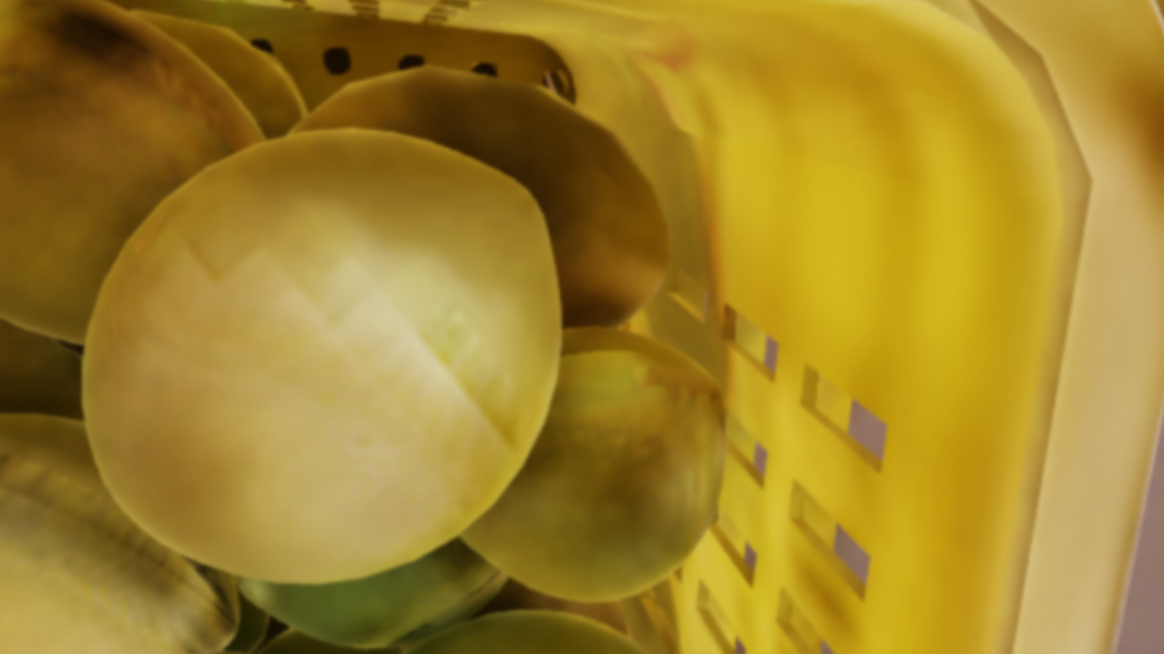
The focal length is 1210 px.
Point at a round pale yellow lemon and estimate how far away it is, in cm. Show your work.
Pixel: (250, 351)
Opposite edges: (84, 355), (560, 355)
Size in the image = 560 - 84 = 476 px
Real size: about 5.4 cm
Distance from the camera = focal length * real size / size in the image = 1210 * 5.4 / 476 = 13.7 cm
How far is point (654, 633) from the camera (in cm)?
24.7
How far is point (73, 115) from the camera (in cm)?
15.1
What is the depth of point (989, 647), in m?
0.118
